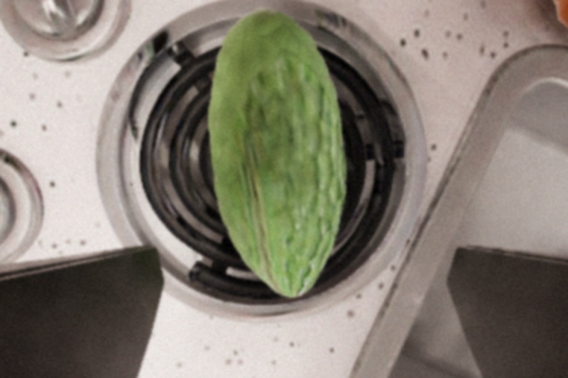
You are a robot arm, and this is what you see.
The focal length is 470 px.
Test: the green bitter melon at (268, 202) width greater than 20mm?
Yes

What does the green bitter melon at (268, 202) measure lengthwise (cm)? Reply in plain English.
The span of the green bitter melon at (268, 202) along its longest direction is 9.2cm.

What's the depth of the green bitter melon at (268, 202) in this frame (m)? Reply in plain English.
Measured from the camera, the green bitter melon at (268, 202) is 0.138m away.

